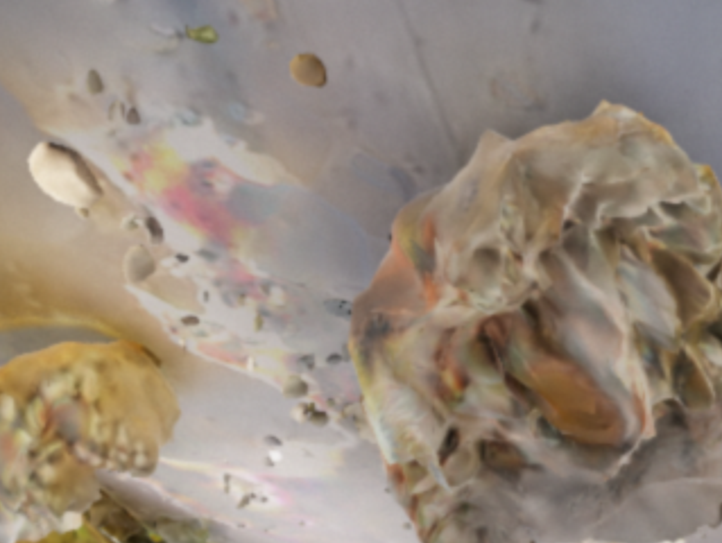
Q: How far back from the lens is pixel (x=607, y=374)? Reply in plain English.
A: The depth at pixel (x=607, y=374) is 14.0 cm.
Q: Please report the distance between the lens and pixel (x=621, y=460). Reply in plain English.
A: Pixel (x=621, y=460) is at a depth of 14.4 cm.
Q: So how far away from us is pixel (x=657, y=412) in this picture? Reply in plain English.
A: The depth of pixel (x=657, y=412) is 14.9 cm.
Q: What's the z-distance of pixel (x=677, y=247) from the camera? Reply in plain English.
A: The depth of pixel (x=677, y=247) is 14.4 cm.
Q: which one is more distant pixel (x=693, y=374) or pixel (x=381, y=363)
Reply in plain English.
A: In this photo, of pixel (x=693, y=374) and pixel (x=381, y=363), the more distant one is pixel (x=381, y=363).
